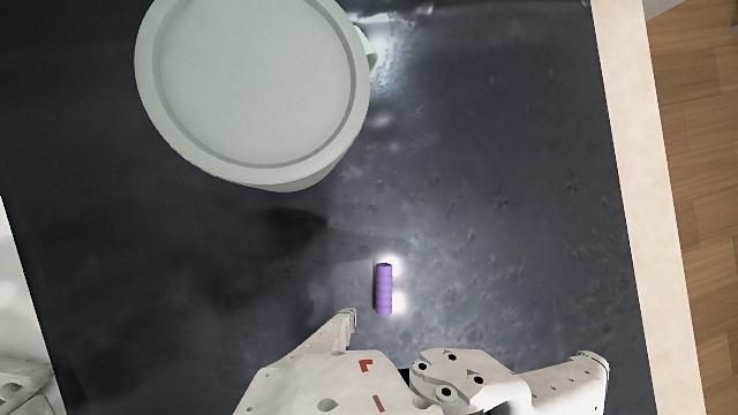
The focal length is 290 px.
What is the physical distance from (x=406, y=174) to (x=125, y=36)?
0.209 meters

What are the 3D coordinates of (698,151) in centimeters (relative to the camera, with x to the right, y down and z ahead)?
(146.6, -24.9, 127.7)

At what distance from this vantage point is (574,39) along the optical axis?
0.837 ft

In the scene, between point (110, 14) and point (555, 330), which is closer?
point (110, 14)

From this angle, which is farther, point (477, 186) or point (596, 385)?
point (477, 186)

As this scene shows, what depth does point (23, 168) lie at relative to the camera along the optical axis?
0.175m

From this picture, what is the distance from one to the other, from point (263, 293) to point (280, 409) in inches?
5.87

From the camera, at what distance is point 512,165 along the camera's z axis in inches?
9.62

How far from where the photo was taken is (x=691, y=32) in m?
1.258

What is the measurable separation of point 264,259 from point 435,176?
0.144 metres

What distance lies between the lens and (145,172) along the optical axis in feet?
0.618

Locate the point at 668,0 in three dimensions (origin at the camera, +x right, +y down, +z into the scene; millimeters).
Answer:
(613, -424, 588)

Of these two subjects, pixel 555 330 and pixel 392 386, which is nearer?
pixel 392 386

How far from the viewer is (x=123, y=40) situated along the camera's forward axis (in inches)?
7.28

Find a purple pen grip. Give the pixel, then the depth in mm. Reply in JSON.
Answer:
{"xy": [385, 293], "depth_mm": 210}

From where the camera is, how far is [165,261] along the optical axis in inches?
7.54

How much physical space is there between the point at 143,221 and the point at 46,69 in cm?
10.8

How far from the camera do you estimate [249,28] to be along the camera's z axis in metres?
0.112

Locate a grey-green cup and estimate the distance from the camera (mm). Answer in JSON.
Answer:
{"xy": [223, 90], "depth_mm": 110}
